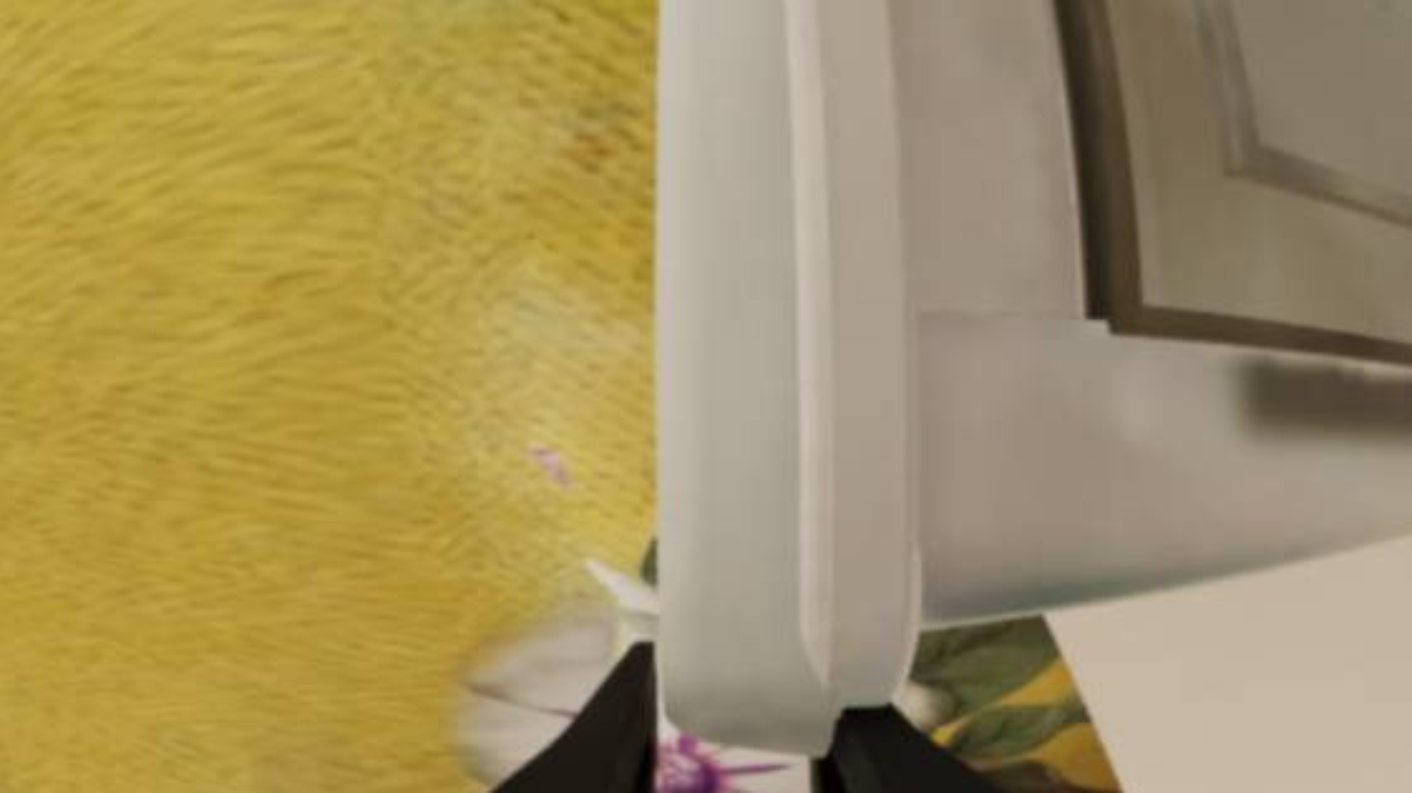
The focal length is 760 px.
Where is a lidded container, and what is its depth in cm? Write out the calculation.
Position in the image: (706, 421)
Edges: (654, 323), (797, 313)
Apparent span = √((797 - 654)² + (323 - 313)²) = 143 px
Physical span ≈ 1.7 cm
Distance from the camera = focal length × physical span / apparent span = 760 × 1.7 / 143 = 9.0 cm
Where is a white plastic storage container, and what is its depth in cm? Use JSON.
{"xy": [1227, 547], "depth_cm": 8.6}
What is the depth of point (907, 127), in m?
0.077
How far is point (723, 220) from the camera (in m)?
0.082
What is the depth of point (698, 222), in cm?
8.2
